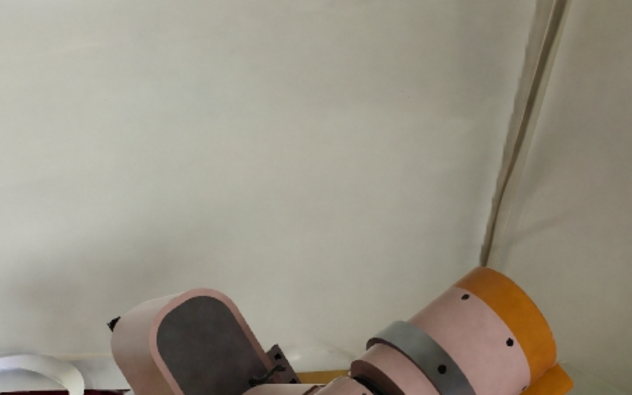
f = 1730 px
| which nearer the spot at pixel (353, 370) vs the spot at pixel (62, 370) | the spot at pixel (353, 370) |
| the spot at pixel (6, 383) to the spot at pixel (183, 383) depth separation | 0.25m |
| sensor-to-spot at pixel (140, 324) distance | 0.84m |
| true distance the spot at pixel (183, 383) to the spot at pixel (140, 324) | 0.04m |
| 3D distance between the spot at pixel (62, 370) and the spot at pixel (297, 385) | 0.35m |
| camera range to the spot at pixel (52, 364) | 1.08m |
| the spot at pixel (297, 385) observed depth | 0.76m |
